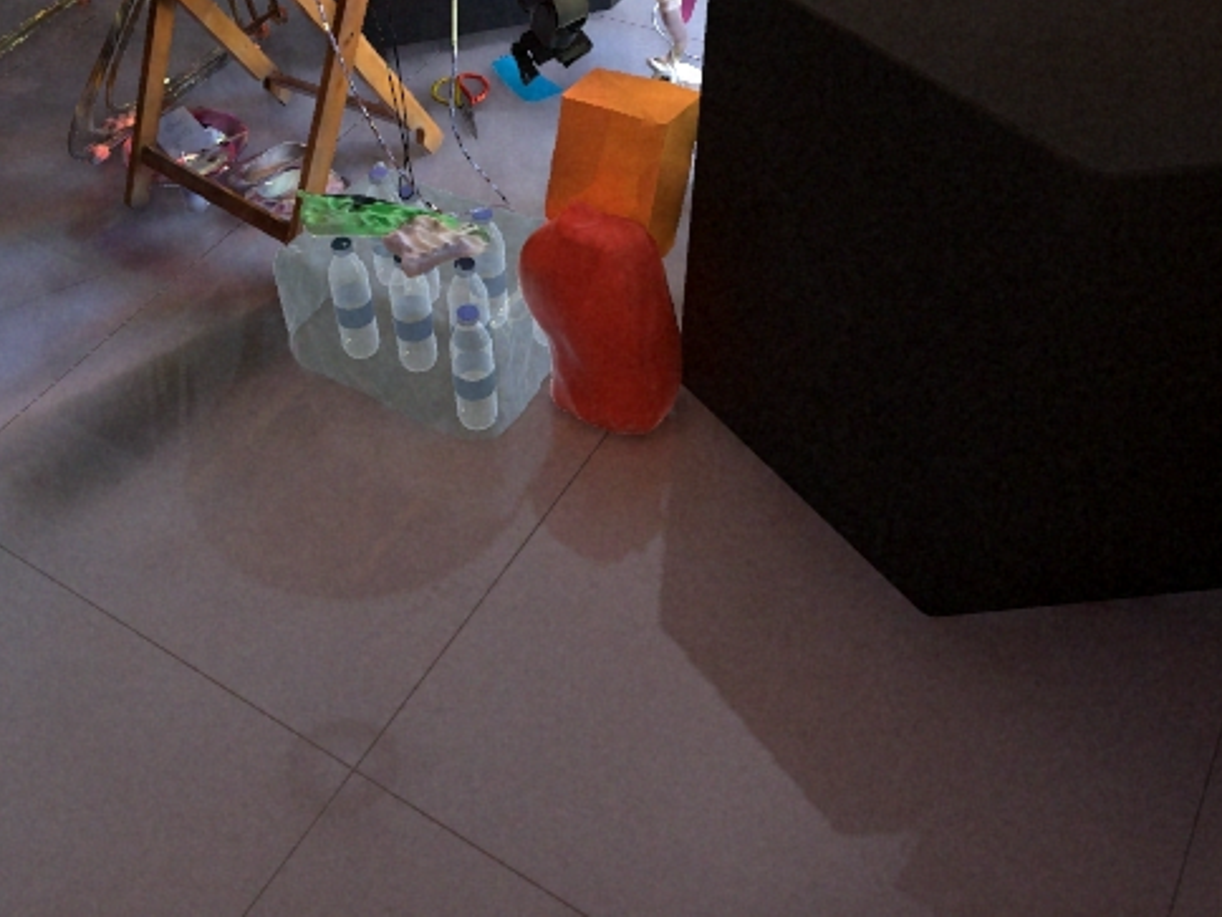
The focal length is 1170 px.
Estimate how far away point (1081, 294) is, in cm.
97.3
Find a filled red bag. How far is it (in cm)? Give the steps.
Location: (614, 215)
Endpoints: (592, 424), (616, 71)
Size in the image = √((616 − 592)² + (424 − 71)²) = 354 px
Actual size ≈ 44.8 cm
Depth = focal length × actual size / size in the image = 1170 × 44.8 / 354 = 148.1 cm
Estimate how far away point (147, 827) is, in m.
1.26
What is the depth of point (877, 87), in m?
1.05
